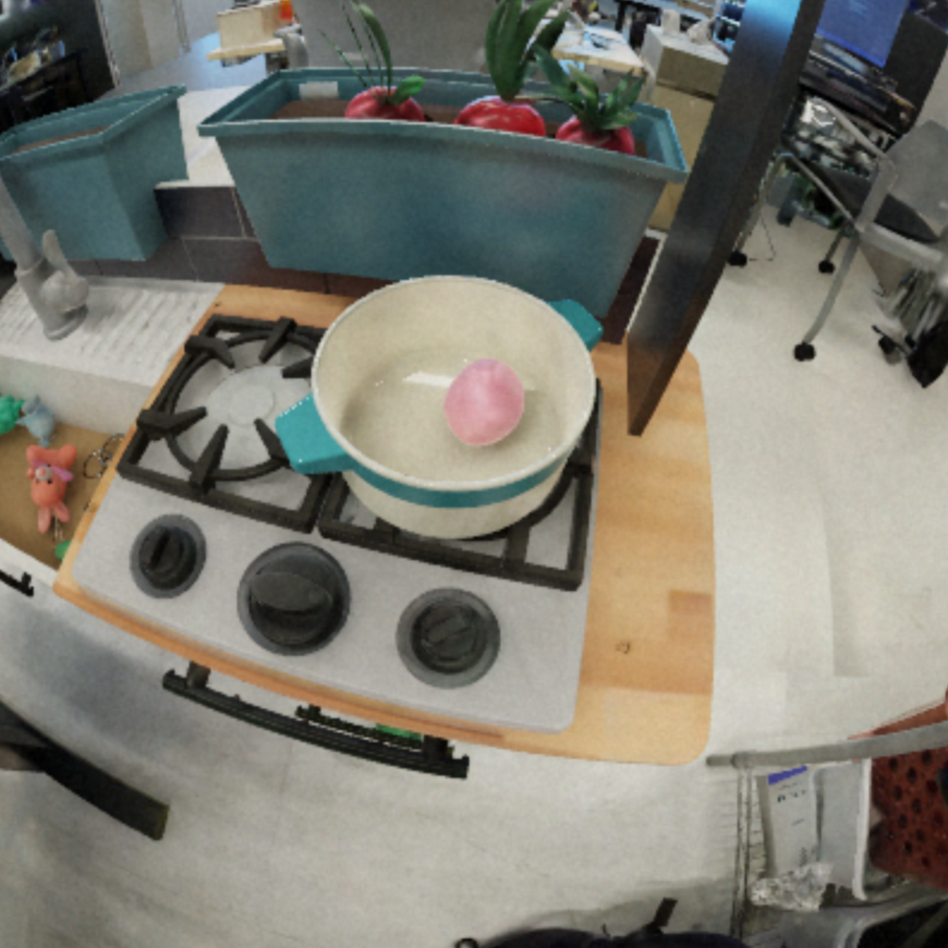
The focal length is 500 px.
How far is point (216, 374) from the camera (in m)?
0.306
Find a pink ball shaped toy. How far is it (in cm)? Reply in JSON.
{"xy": [496, 393], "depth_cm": 22.7}
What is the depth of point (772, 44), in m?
0.131
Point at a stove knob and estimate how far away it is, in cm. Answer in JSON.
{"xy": [465, 635], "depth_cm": 21.5}
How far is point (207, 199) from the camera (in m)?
0.303
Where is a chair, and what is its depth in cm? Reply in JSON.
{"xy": [874, 207], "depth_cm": 84.8}
